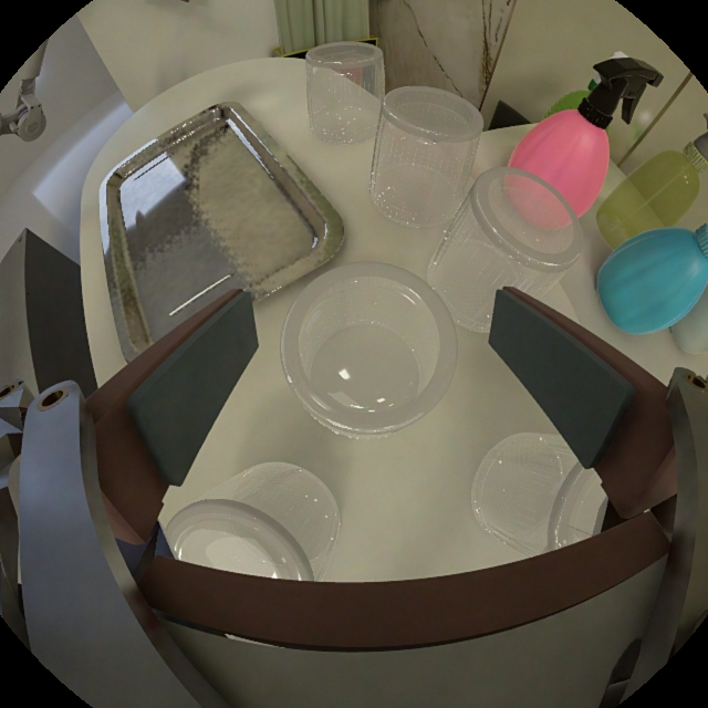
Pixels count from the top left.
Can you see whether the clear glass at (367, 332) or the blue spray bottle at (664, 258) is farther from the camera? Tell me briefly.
It's the blue spray bottle.
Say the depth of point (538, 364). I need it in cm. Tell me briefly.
6.6 cm.
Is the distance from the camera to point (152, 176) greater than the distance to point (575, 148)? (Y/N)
Y
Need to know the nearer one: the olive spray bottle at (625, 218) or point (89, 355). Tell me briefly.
Should be the olive spray bottle at (625, 218).
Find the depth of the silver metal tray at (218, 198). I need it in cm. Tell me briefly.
Approximately 23.9 cm.
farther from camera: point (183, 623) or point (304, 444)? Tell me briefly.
Point (304, 444) is farther.
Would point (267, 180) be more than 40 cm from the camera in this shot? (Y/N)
N
